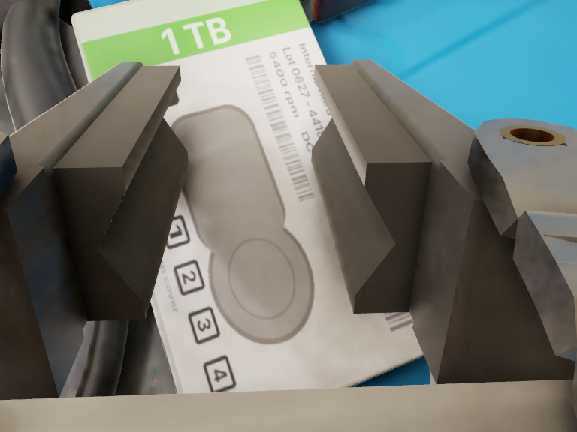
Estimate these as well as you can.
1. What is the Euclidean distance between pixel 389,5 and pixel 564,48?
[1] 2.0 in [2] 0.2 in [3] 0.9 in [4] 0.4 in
[1] 2.0 in
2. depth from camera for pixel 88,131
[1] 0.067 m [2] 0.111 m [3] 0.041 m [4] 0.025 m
[1] 0.067 m
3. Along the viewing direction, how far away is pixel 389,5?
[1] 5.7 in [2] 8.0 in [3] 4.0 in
[1] 5.7 in
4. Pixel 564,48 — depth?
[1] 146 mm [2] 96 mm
[1] 146 mm
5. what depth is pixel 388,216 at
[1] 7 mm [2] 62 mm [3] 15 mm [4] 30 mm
[2] 62 mm
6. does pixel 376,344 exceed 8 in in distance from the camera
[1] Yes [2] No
[2] No
